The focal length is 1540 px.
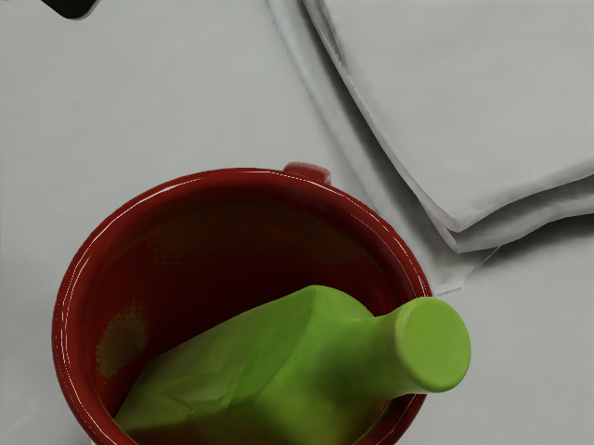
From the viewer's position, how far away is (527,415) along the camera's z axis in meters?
0.444

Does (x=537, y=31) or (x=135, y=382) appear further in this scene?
(x=537, y=31)

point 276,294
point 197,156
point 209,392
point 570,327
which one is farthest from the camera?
point 197,156

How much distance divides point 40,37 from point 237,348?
178 millimetres

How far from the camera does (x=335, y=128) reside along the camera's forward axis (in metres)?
0.497

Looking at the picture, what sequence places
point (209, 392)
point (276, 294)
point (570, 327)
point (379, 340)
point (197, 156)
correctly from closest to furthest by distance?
1. point (379, 340)
2. point (209, 392)
3. point (276, 294)
4. point (570, 327)
5. point (197, 156)

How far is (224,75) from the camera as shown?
51.0 cm

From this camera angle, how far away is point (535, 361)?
45.4cm

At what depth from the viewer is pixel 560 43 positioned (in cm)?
49.4

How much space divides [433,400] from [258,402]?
10.5 centimetres

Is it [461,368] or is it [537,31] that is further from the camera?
[537,31]

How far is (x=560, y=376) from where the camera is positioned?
0.451 meters

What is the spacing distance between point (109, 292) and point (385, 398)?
3.15 inches

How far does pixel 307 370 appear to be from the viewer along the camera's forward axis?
0.350 m

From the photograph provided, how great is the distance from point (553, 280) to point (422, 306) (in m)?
0.146

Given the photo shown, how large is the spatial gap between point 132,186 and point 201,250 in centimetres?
8.6

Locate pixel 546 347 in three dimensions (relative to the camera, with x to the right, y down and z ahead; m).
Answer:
(0.074, 0.037, 0.457)

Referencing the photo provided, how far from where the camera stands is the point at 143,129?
19.51 inches

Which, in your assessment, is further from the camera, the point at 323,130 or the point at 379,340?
the point at 323,130

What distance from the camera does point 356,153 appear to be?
49.0 centimetres

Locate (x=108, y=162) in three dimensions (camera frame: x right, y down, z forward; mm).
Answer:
(-60, -19, 488)

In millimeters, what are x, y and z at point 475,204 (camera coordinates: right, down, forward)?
(53, -5, 458)
